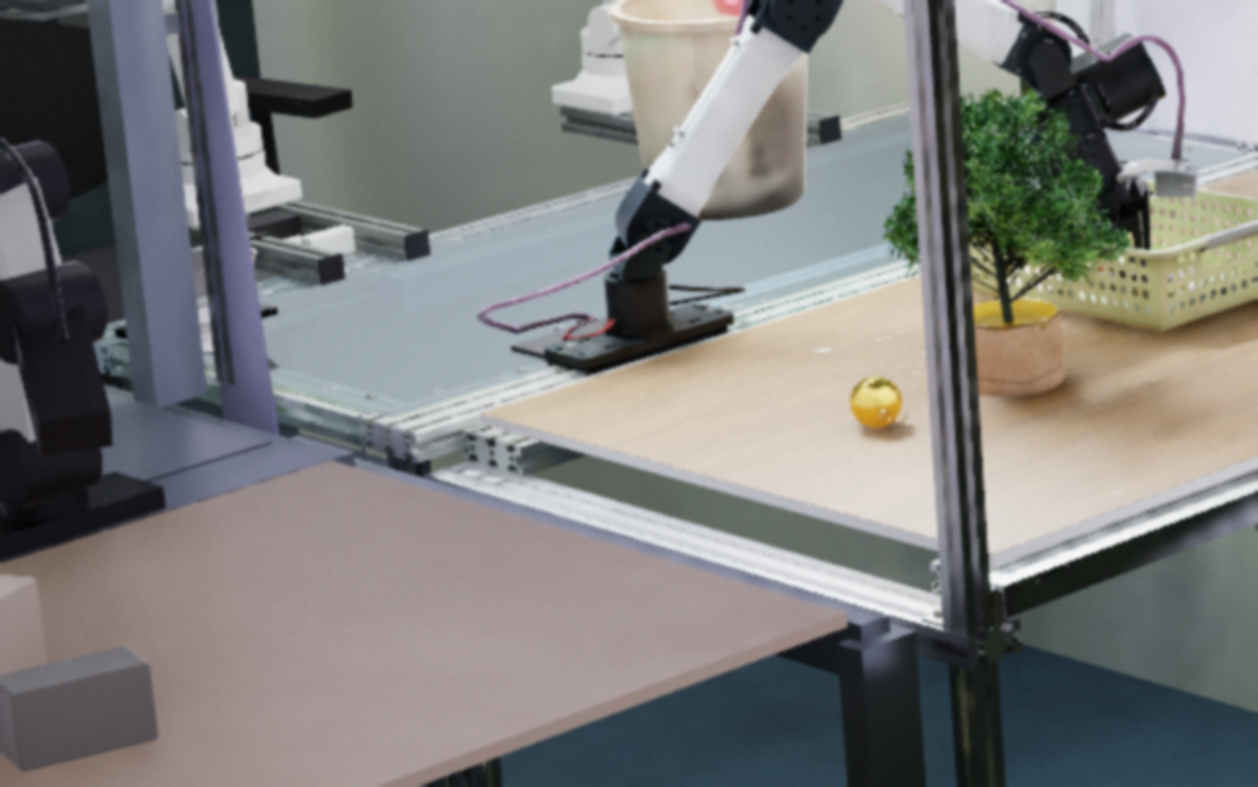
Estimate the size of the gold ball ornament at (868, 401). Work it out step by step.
True size ~ 4.9 cm
Opposite edges: (849, 401), (902, 401)
Size in pixels = 902 - 849 = 53 px
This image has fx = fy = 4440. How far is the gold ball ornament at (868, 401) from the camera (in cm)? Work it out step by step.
Depth = focal length * true size / size in pixels = 4440 * 4.9 / 53 = 410.5 cm
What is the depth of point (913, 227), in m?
4.153
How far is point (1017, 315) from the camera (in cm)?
421.1
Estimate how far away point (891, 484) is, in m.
3.922
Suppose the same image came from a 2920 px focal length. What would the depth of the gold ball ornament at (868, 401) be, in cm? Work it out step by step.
Depth = focal length * true size / size in pixels = 2920 * 4.9 / 53 = 270.0 cm
